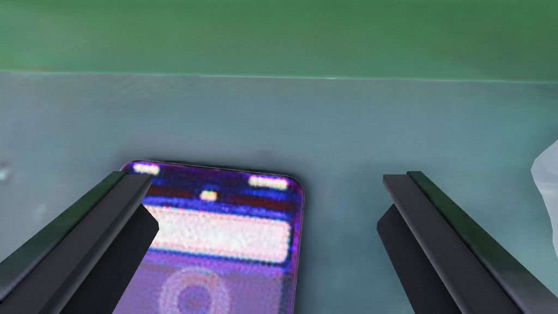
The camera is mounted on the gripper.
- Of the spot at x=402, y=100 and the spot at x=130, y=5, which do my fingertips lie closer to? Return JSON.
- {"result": "spot at x=402, y=100"}
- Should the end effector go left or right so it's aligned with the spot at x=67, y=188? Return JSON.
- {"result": "left"}
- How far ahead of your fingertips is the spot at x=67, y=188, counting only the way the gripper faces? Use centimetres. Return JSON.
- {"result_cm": 3.1}
